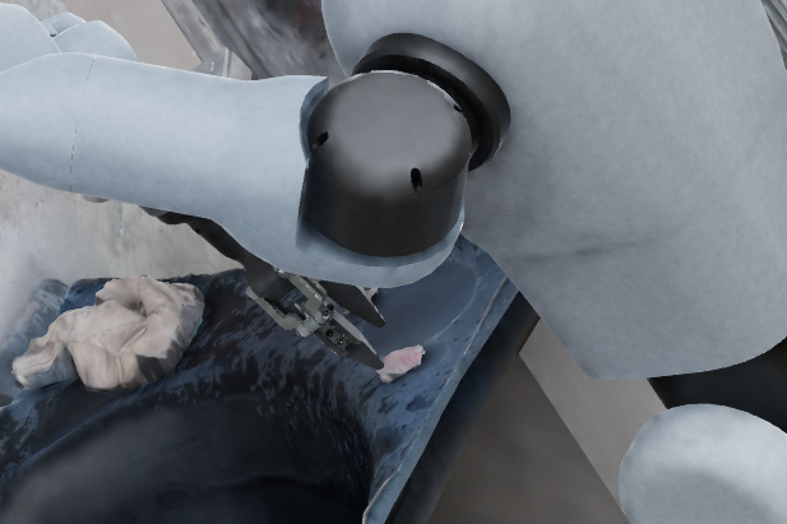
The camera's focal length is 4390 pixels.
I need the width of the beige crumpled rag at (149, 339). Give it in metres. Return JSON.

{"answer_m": 0.13}

